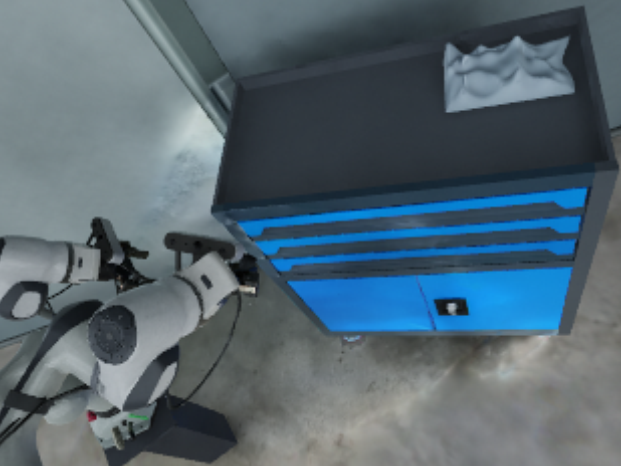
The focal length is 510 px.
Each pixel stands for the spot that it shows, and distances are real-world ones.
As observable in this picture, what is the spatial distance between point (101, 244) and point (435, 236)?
720 millimetres

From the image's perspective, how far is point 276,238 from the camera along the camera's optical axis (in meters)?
1.222

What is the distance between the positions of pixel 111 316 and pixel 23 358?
0.739m

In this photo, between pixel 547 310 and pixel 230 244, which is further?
pixel 547 310

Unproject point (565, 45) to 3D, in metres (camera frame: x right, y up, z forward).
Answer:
(0.518, 0.381, 1.087)

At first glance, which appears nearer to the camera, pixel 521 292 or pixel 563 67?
pixel 563 67

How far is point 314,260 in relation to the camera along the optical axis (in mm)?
1307

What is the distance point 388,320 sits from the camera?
5.400ft

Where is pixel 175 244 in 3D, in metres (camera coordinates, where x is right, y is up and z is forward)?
(-0.202, -0.017, 0.759)

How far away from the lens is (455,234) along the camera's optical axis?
1131 mm

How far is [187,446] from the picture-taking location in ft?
5.490

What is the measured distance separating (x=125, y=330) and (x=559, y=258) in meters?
0.985

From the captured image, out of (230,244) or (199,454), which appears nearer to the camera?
(230,244)

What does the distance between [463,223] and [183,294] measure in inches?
25.50

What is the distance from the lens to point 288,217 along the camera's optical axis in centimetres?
113.2

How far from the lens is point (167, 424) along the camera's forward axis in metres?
1.415

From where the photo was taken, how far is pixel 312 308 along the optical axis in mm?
1614

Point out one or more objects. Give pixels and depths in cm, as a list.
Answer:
- light grey rag (539,73): 105.7 cm
- plain blue cabinet door (334,300): 153.7 cm
- blue drawer (463,236): 115.0 cm
